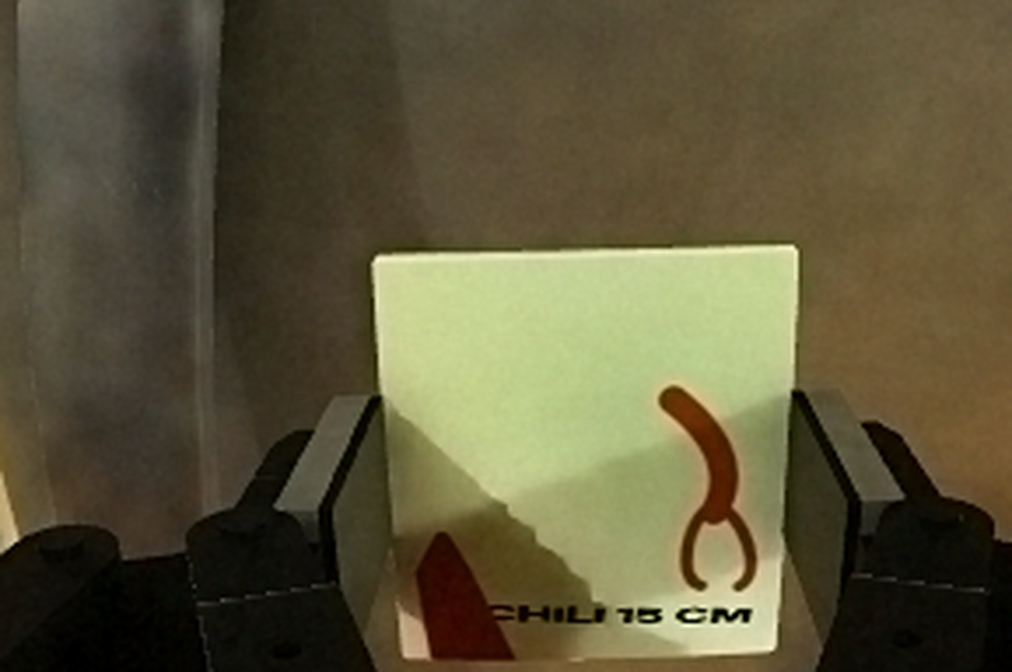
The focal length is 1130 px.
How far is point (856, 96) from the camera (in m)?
0.217
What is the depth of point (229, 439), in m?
0.270
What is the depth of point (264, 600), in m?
0.087
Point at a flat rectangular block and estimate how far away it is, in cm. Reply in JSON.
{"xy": [628, 390], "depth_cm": 14.8}
